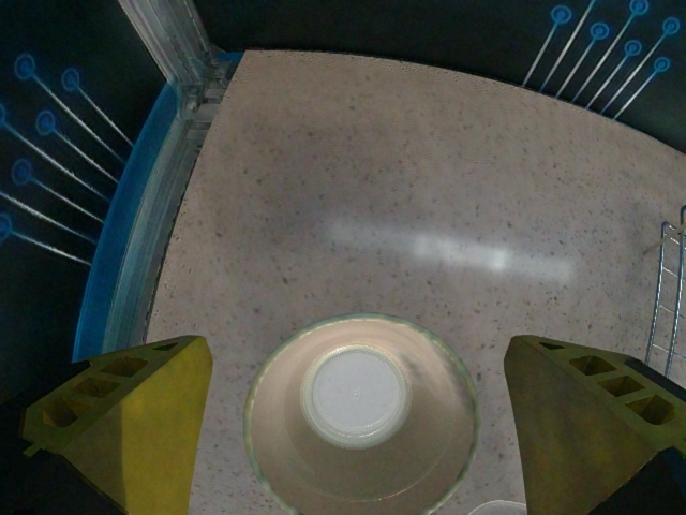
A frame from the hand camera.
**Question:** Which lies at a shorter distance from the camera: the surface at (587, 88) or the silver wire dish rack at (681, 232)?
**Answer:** the silver wire dish rack at (681, 232)

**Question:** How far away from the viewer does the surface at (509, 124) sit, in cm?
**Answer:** 24.2 centimeters

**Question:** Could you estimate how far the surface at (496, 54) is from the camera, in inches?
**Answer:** 9.2 inches

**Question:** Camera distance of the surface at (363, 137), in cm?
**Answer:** 23.9 centimeters

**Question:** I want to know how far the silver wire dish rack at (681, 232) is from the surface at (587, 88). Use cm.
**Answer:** 15.5 centimeters

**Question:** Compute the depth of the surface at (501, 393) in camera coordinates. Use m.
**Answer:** 0.190 meters

